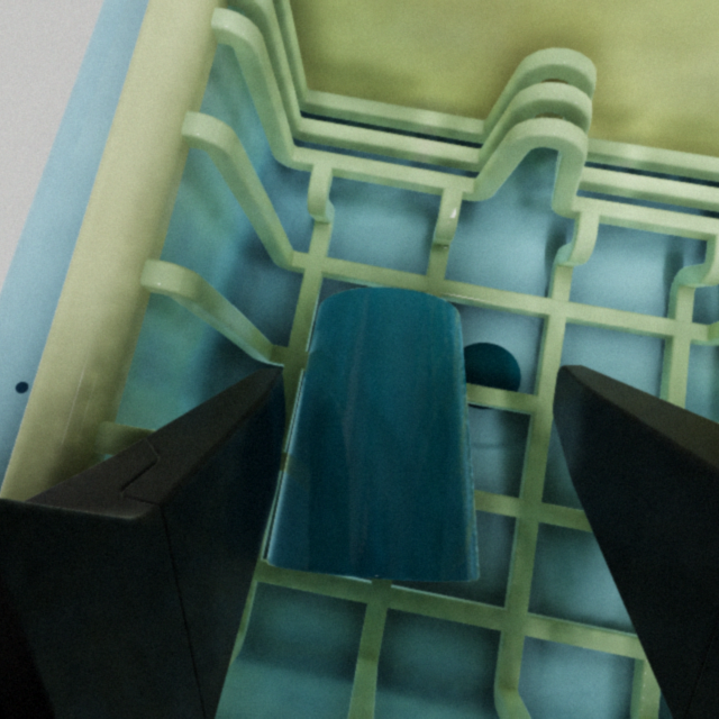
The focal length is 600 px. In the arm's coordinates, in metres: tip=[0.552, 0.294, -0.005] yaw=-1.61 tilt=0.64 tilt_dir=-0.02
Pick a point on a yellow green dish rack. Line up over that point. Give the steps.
Yellow green dish rack: pixel (576, 58)
Spot straight below the gripper: (411, 409)
Offset right in the image ≈ 0.030 m
Offset up in the image ≈ 0.061 m
Image right, in the arm's axes = (cos(yaw), sin(yaw)) = (cos(-1.61), sin(-1.61)) = (-0.039, -0.999)
Image up, in the arm's axes = (-sin(yaw), cos(yaw)) = (0.999, -0.039)
Move = offset right × image right + offset up × image up = 0.030 × (-0.039, -0.999) + 0.061 × (0.999, -0.039) = (0.060, -0.032) m
Target = tip + move = (0.552, 0.294) + (0.060, -0.032) = (0.612, 0.262) m
Distance to move = √(0.060² + (-0.032)²) = 0.068 m
Already lined up (within 0.02 m)? 0.068 ≥ 0.02, so no
